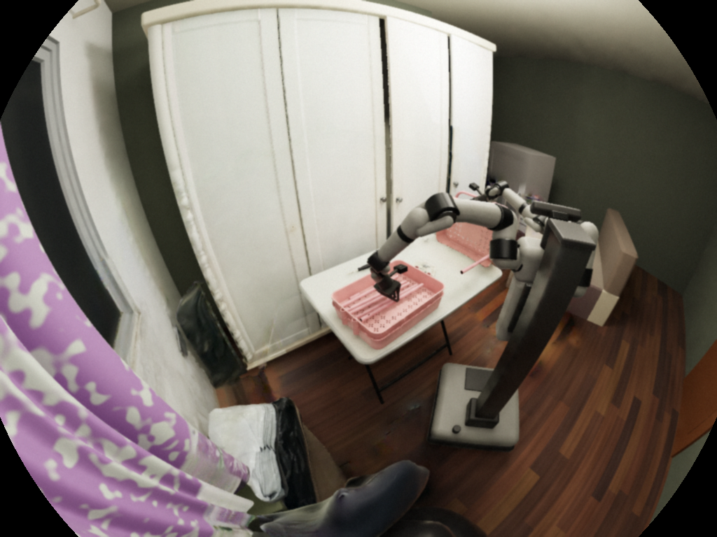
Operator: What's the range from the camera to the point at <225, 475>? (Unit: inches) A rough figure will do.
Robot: 19 in
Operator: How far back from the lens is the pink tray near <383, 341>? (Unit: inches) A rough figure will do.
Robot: 37 in
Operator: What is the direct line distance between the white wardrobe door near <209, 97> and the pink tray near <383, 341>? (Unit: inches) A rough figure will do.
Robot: 47 in
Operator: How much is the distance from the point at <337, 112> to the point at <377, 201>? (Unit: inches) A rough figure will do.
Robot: 23 in
